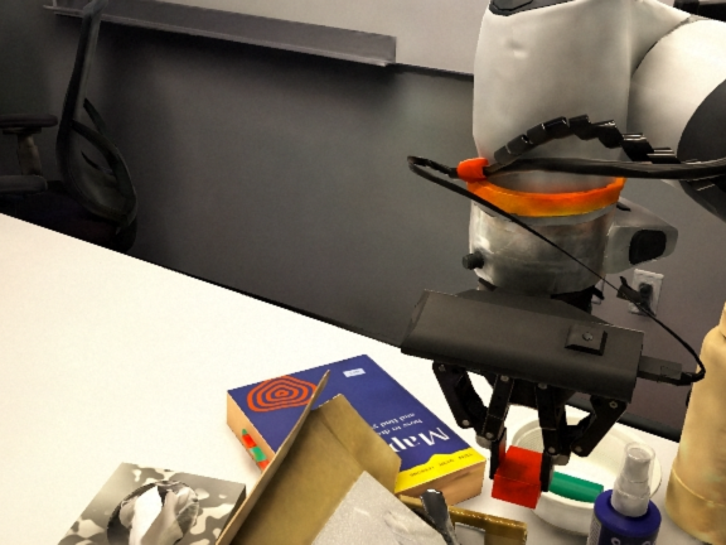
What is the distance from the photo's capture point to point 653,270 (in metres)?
2.02

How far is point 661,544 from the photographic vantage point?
803 millimetres

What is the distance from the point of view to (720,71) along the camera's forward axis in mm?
424

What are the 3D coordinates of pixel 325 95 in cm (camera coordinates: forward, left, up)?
(234.2, 10.5, 50.2)

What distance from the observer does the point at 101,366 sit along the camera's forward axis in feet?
3.51

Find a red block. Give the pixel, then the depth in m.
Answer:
[514,478], 0.598 m

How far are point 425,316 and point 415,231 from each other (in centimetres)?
187.6

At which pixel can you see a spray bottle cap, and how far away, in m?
(629, 477), 0.617 m

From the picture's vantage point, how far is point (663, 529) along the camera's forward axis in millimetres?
822

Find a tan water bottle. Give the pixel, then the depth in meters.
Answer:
(714, 462), 0.772 meters

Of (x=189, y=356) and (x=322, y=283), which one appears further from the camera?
(x=322, y=283)

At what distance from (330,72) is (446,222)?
1.739 feet

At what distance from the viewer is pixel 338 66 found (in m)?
2.29

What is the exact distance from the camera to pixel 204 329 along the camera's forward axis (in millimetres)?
1164

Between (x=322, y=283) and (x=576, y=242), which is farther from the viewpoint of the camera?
(x=322, y=283)

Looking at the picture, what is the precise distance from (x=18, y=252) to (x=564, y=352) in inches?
45.74

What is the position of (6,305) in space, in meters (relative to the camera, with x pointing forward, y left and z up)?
(1.212, 0.521, -0.049)

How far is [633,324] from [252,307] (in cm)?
122.3

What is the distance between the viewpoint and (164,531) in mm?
606

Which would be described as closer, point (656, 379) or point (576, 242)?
point (656, 379)
